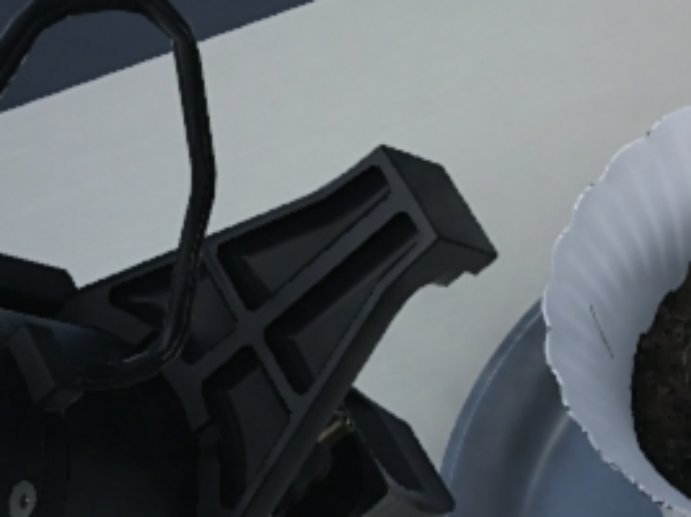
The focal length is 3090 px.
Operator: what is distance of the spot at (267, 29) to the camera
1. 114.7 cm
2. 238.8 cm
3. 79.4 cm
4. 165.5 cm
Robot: 3. 79.4 cm
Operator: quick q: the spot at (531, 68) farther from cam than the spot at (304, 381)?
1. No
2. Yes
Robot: 2. Yes
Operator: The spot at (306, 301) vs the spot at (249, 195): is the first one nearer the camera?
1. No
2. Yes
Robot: 2. Yes
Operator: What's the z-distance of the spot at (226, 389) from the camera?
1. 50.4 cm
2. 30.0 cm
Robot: 1. 50.4 cm
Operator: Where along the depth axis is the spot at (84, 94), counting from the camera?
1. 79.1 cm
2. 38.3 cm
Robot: 1. 79.1 cm
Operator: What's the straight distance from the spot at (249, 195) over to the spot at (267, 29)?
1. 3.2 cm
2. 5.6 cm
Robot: 2. 5.6 cm
